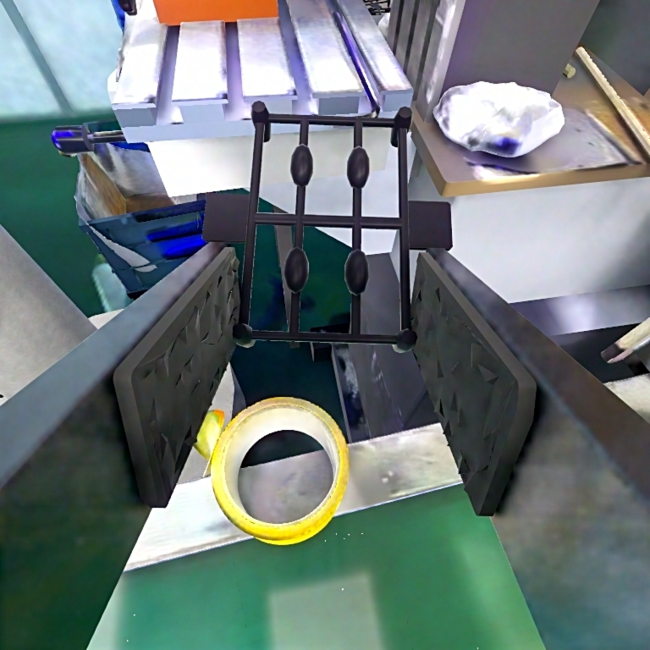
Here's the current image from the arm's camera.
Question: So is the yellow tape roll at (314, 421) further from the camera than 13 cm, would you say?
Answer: yes

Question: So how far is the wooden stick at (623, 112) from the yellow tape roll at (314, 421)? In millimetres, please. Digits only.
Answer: 347

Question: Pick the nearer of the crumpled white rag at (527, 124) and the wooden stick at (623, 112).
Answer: crumpled white rag

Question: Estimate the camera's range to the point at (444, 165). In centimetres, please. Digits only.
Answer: 27.1

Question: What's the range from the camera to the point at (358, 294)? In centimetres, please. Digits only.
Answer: 8.9

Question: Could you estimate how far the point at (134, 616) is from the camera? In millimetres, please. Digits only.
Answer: 251

